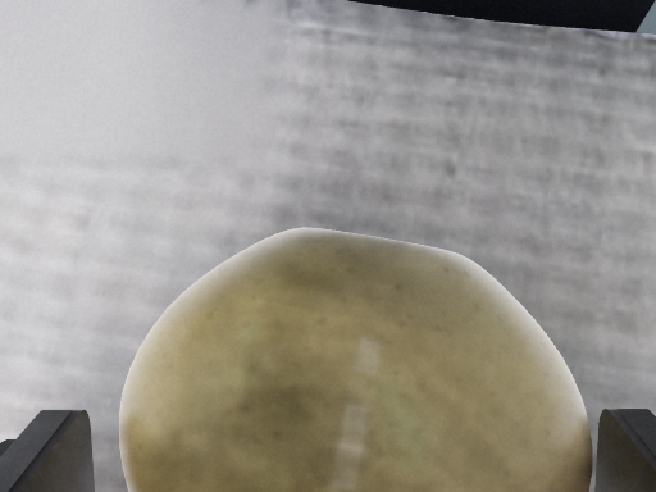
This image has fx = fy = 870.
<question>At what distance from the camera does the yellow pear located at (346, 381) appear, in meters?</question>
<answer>about 0.115 meters</answer>
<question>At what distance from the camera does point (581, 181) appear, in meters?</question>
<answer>about 0.201 meters</answer>
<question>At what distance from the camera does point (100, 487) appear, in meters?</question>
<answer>about 0.186 meters</answer>
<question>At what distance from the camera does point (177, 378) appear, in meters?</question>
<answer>about 0.125 meters</answer>
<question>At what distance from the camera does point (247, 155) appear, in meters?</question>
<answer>about 0.206 meters</answer>
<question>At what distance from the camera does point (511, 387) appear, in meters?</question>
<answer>about 0.120 meters</answer>
